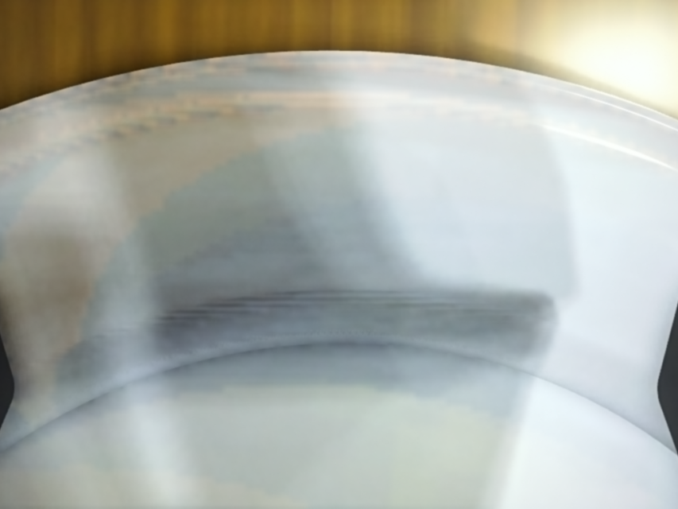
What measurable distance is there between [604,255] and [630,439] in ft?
0.078

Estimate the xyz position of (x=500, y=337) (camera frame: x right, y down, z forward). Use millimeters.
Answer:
(18, 9, 101)

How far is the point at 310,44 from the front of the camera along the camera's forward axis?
103mm

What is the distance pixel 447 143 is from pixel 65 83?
0.042 meters

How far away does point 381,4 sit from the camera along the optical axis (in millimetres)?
103

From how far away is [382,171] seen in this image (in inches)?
3.71

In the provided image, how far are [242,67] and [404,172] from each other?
19mm

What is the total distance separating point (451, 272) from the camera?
9.6cm

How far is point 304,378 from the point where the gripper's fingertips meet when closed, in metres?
0.025

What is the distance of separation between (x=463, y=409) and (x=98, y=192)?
4.6 cm

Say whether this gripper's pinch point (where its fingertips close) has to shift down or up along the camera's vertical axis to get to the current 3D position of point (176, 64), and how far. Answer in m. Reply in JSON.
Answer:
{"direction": "up", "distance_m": 0.026}

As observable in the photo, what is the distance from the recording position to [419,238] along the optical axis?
0.096 m

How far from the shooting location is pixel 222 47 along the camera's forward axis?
4.03 inches

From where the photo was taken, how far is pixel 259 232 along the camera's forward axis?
0.311 feet

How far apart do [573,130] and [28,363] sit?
2.36 inches

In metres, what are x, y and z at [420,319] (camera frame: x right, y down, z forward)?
(0.009, 0.007, 0.100)

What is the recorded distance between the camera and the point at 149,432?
0.339 ft

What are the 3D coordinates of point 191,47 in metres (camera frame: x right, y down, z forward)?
(-0.016, -0.023, 0.102)

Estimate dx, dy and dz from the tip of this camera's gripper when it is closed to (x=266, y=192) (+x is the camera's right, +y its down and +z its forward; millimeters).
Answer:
(-7, -13, 14)

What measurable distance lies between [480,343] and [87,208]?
0.144 ft

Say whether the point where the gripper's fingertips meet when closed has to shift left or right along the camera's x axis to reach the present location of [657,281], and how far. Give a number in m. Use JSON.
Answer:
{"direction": "right", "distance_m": 0.034}

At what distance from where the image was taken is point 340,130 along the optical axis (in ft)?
0.306
